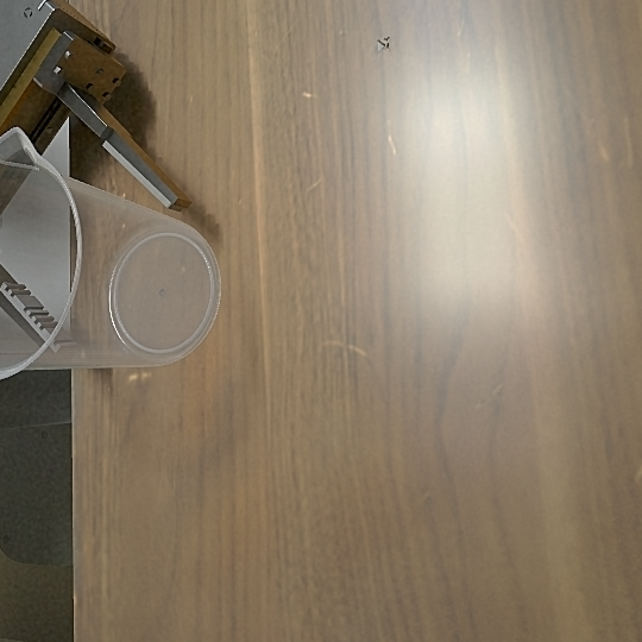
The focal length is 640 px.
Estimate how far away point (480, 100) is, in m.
0.247
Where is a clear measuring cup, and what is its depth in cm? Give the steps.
Position in the image: (93, 294)
Edge pixels: (6, 378), (111, 193)
Size in the image = √((111 - 6)² + (378 - 193)²) = 213 px
Real size ≈ 7.3 cm
Depth = focal length × real size / size in the image = 640 × 7.3 / 213 = 21.9 cm
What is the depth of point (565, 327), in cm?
22.6
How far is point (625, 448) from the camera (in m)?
0.214
